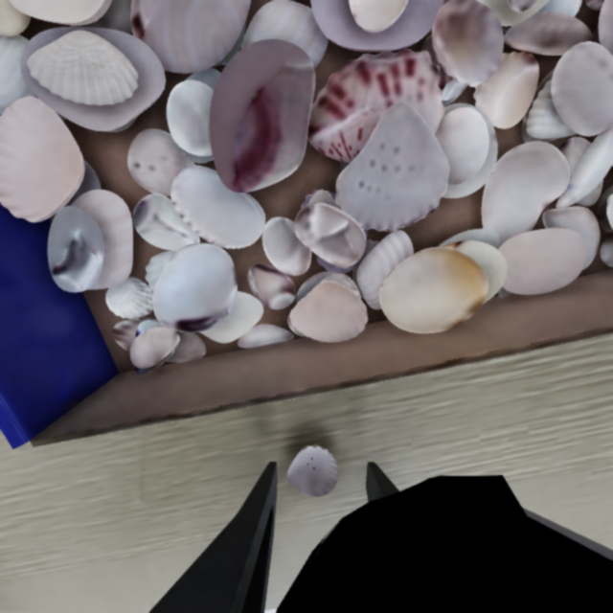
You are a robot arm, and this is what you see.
Grasp planning: width of the purple clam shell near (244, 106)?
Options: 2.7 cm | 1.6 cm | 0.5 cm | 0.9 cm
2.7 cm
Judging from the image, how far is the cream clam shell near (439, 298) from the light grey seashell near (420, 171)?
Options: 8.3 cm | 2.0 cm | 4.0 cm | 17.0 cm
4.0 cm
Tell me: the purple clam shell near (244, 106) or the small pink seashell near (316, 468), which is nearer the camera?
Options: the small pink seashell | the purple clam shell
the purple clam shell
